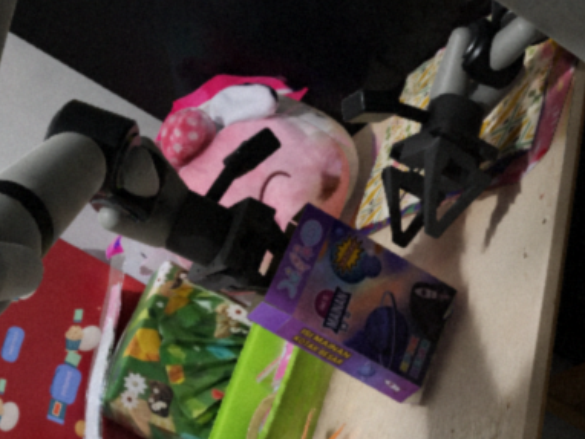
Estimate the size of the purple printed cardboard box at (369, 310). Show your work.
True span ≈ 17.5 cm
Edge pixels: (272, 257), (439, 349)
Apparent span = √((439 − 272)² + (349 − 257)²) = 191 px
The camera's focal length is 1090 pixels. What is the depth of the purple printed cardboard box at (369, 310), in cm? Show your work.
Distance = focal length × true span / apparent span = 1090 × 17.5 / 191 = 99.9 cm
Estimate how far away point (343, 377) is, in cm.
116.7
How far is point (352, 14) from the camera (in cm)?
139.0
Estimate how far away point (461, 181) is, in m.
1.015
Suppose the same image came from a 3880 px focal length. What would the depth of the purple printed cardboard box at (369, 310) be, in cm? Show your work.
Distance = focal length × true span / apparent span = 3880 × 17.5 / 191 = 355.5 cm
